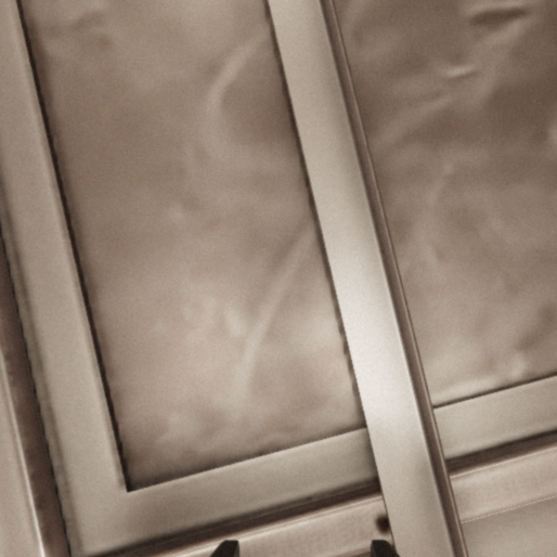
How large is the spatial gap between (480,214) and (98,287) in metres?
0.146

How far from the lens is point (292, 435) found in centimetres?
18.6

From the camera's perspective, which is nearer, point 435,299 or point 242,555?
point 242,555

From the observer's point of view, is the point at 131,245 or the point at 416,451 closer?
the point at 416,451

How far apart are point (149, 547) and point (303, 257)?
0.375 feet

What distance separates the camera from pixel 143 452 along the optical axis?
188 mm

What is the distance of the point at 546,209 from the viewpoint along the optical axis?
19.3cm

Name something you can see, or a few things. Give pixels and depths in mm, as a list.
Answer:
- long silver metal strip [380, 358]: 167 mm

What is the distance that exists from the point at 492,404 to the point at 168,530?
0.122 m

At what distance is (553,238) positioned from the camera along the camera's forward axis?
0.627 feet

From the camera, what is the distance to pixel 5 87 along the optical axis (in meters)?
0.201

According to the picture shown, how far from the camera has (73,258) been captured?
192 millimetres

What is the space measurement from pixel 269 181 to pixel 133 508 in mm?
127

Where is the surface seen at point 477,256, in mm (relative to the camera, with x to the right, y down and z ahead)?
(76, -8, 191)

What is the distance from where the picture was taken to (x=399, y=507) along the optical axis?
161mm

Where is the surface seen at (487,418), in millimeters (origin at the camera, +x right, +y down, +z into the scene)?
(75, 51, 179)

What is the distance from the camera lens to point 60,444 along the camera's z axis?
0.184 metres
